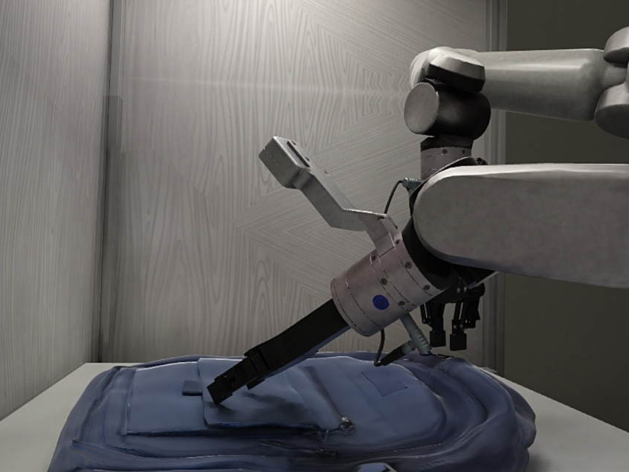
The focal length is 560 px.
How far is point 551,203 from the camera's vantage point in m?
0.337

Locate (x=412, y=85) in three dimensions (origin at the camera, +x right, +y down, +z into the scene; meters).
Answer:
(0.147, -0.226, 0.844)

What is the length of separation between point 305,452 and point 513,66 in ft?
2.116

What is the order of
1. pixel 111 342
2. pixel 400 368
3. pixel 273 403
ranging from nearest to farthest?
pixel 273 403, pixel 400 368, pixel 111 342

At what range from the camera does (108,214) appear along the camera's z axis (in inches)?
43.67

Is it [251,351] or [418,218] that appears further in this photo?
[251,351]

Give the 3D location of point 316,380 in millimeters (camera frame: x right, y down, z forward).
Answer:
(2, 161, 628)

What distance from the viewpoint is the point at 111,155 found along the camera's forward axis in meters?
1.115

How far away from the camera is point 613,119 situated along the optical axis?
75.9cm

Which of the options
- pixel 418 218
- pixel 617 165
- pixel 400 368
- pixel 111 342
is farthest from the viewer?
pixel 111 342

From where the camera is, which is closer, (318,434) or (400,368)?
(318,434)

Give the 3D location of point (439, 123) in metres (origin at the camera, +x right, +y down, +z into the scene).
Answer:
(0.136, -0.123, 0.613)

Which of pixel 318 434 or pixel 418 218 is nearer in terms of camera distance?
pixel 418 218

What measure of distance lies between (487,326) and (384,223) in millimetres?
862

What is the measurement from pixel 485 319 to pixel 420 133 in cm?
71.4

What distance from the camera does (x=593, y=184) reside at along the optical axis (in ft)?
1.072

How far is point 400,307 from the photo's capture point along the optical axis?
428mm

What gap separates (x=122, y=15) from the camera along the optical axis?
3.708 feet

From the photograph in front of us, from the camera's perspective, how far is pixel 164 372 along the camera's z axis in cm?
60.3

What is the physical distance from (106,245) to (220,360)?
0.556 meters

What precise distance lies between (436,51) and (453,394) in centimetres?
38.3

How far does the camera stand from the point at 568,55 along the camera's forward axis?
2.598 ft

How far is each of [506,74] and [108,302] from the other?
82.8 centimetres
